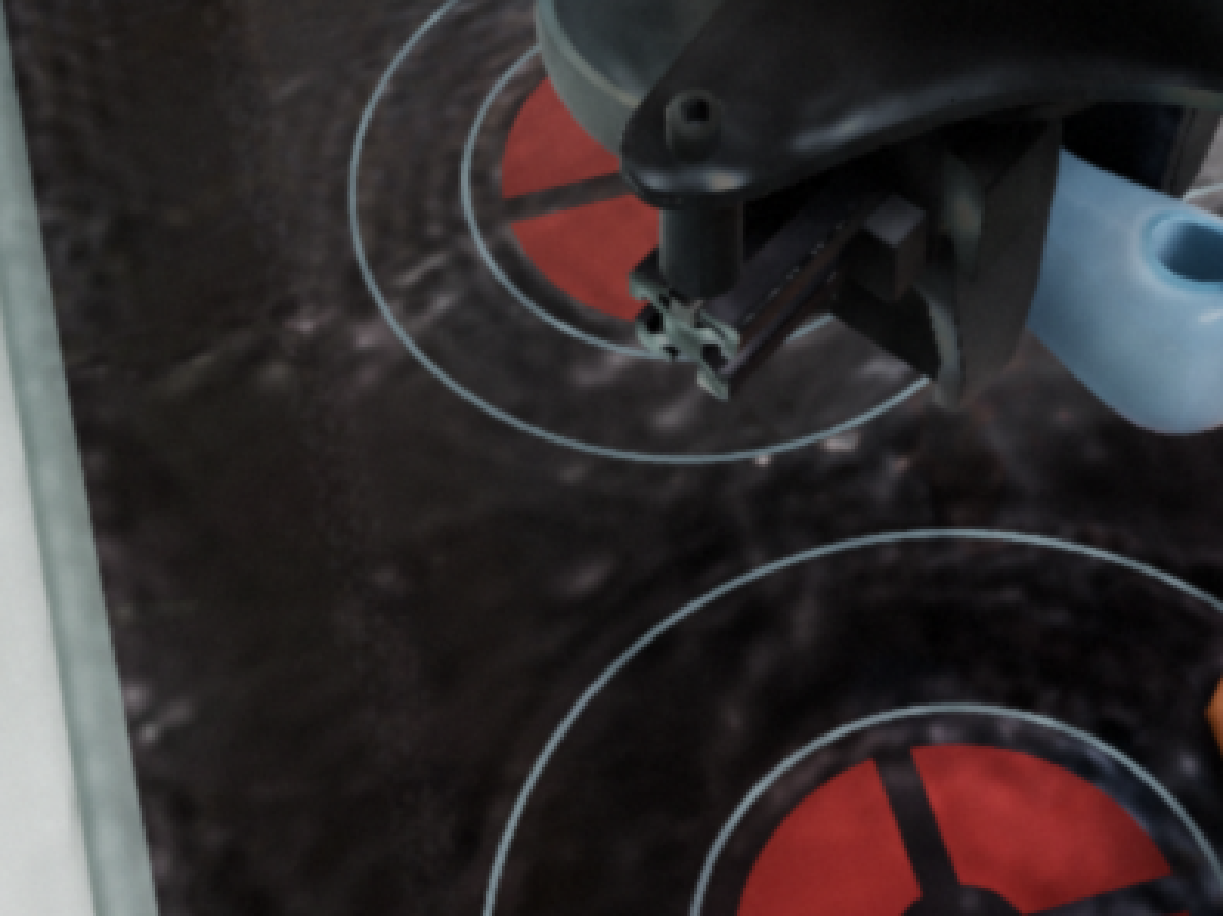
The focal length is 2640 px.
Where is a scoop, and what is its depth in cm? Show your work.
Location: (1153, 270)
Edges: (1108, 406), (1195, 204)
Size in the image = √((1195 - 1108)² + (406 - 204)²) = 220 px
Real size ≈ 2.2 cm
Distance from the camera = focal length · real size / size in the image = 2640 · 2.2 / 220 = 26.4 cm
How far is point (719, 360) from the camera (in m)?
0.223
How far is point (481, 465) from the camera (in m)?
0.327
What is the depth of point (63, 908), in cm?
30.2
